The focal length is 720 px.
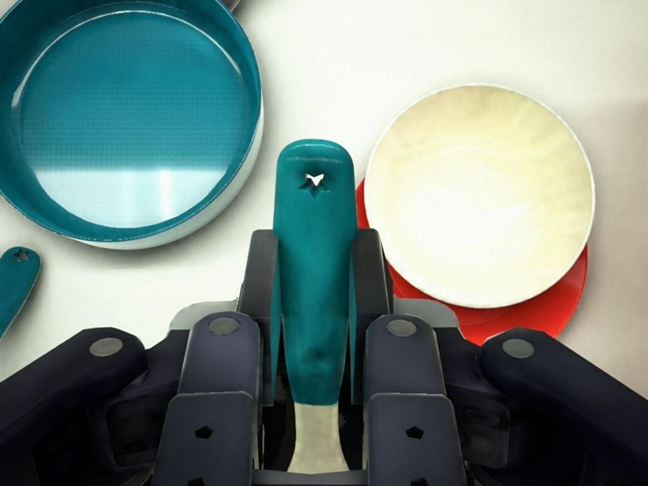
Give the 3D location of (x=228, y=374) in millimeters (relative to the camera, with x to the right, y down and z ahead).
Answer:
(-15, 20, 110)

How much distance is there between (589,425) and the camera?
0.102m

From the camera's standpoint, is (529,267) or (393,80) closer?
(529,267)

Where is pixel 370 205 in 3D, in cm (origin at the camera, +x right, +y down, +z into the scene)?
(1.7, -1.4, 25.8)

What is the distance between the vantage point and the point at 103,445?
0.390 feet

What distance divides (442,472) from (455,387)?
31 millimetres

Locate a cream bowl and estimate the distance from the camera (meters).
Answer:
(437, 194), 0.290 meters

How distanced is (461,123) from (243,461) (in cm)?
21.6

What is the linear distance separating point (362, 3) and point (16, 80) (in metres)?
0.150

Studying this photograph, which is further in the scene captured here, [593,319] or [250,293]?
[593,319]

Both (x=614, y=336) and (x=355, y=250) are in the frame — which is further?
(x=614, y=336)

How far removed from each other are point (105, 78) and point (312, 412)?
18.6 centimetres

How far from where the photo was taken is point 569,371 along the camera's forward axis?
0.363 ft

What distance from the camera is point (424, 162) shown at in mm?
288

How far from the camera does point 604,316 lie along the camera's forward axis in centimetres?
28.9

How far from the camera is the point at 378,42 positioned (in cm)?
30.8

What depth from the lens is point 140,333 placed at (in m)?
0.290

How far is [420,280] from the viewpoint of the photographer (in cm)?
26.1
